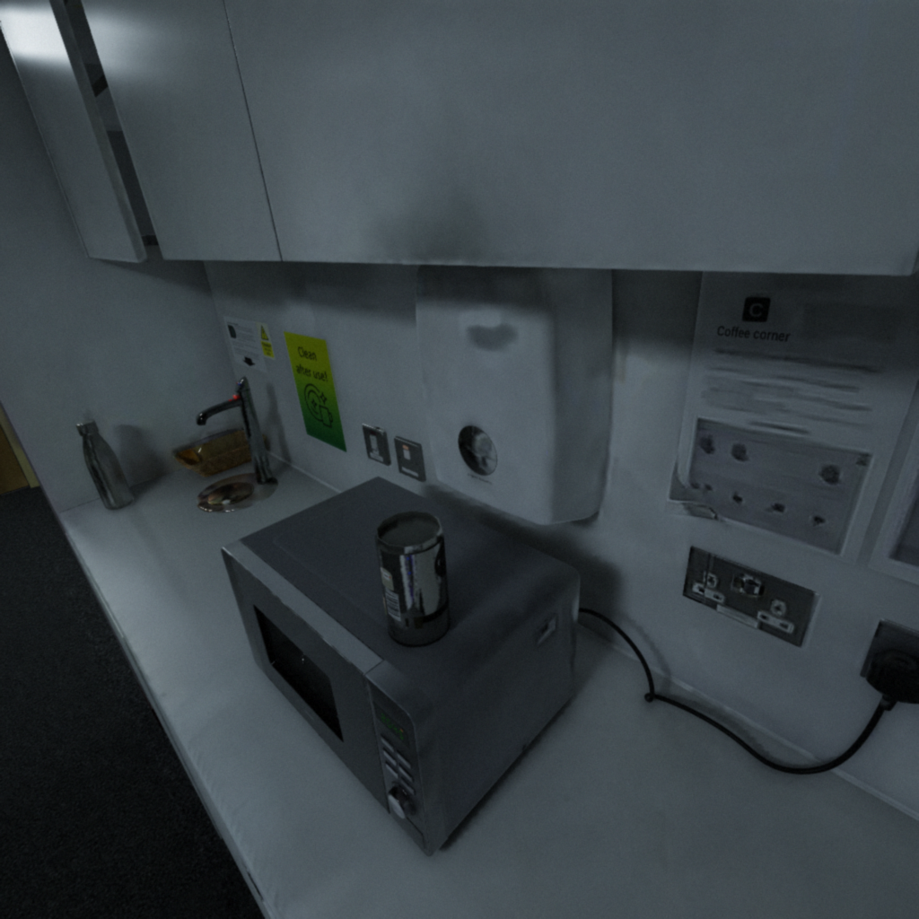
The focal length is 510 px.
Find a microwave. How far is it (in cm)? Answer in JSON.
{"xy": [360, 679], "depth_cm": 54.3}
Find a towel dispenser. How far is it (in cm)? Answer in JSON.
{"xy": [539, 361], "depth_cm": 59.1}
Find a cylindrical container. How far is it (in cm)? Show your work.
Location: (403, 550)
Edges: (407, 511), (417, 647)
Size in pixels = sqrt((417 - 407)**2 + (647 - 511)**2) = 136 px
Real size ~ 14.7 cm
Distance from the camera = focal length * real size / size in pixels = 510 * 14.7 / 136 = 55.1 cm
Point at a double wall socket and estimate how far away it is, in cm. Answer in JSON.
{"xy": [753, 603], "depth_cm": 65.0}
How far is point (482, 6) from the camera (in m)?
0.323
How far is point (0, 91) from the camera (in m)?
1.146
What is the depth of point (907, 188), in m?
0.219
